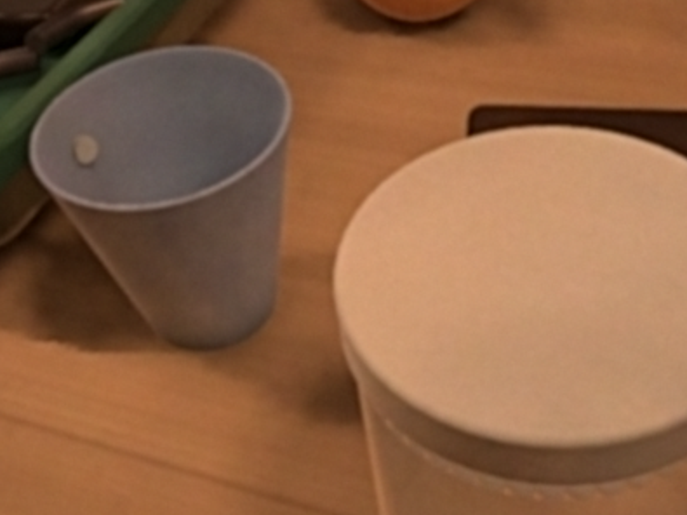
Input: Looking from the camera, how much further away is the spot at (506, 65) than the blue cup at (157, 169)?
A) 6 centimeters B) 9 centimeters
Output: B) 9 centimeters
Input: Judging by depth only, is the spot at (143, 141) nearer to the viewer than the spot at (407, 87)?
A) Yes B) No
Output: A) Yes
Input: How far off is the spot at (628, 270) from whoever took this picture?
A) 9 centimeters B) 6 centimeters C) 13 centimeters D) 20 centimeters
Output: D) 20 centimeters
